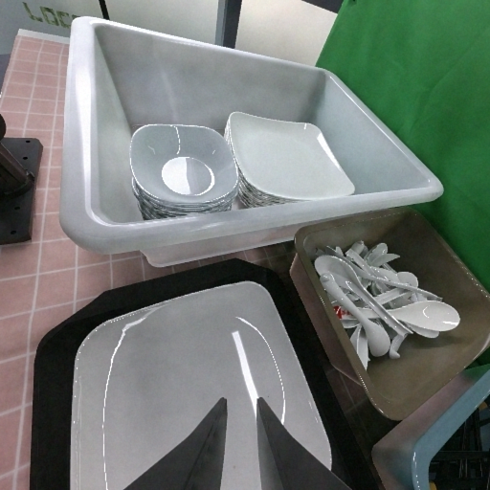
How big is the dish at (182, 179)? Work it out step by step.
Physical size ≈ 12.7 cm
Edge pixels: (130, 165), (237, 165)
Apparent size = 237 - 130 = 107 px
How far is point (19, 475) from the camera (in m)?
0.17
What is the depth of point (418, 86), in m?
0.34
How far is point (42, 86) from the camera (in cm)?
40.0
